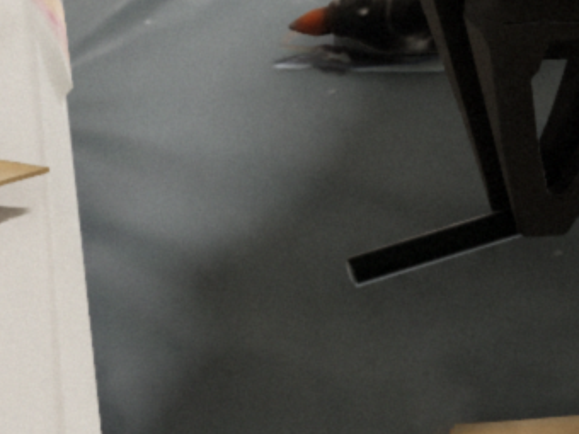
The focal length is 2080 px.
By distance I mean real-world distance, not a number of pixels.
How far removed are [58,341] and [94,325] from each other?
0.412 ft

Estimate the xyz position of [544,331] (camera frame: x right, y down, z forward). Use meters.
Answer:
(0.073, 0.033, 0.594)

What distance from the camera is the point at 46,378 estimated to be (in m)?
0.493

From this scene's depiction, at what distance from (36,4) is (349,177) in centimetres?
12.0

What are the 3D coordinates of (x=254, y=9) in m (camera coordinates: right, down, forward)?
(-0.014, -0.082, 0.821)

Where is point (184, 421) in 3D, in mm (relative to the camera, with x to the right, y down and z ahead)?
(-29, 57, 585)

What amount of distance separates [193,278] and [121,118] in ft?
0.405

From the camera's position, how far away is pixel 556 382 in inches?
22.50

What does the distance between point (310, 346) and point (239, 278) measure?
49 millimetres

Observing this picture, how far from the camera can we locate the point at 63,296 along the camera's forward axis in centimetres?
54.6

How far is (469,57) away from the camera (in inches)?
22.66

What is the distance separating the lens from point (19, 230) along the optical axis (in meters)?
0.558

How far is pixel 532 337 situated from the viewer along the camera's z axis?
0.592 metres

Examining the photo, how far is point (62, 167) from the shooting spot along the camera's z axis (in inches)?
25.03

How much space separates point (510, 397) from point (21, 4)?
0.736 ft

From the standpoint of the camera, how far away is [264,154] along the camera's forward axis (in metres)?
0.715

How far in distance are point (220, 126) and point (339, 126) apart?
45 mm

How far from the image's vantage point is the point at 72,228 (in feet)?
2.035
